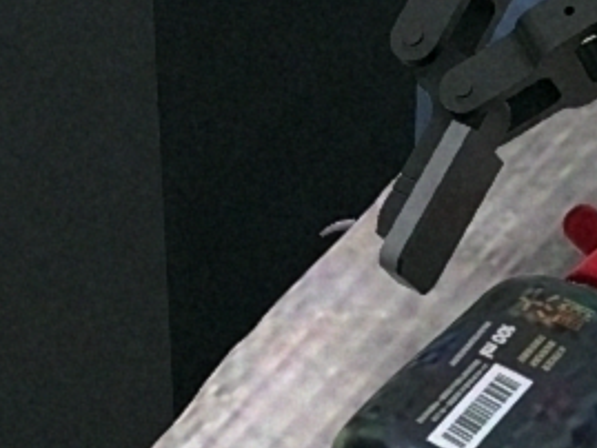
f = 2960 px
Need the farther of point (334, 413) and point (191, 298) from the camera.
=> Point (191, 298)
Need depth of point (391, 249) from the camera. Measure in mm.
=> Approx. 680mm
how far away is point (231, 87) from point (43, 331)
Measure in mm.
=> Approx. 130mm
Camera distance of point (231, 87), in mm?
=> Approx. 941mm
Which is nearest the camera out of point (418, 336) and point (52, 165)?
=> Point (418, 336)
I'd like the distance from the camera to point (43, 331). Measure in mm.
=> Approx. 1019mm
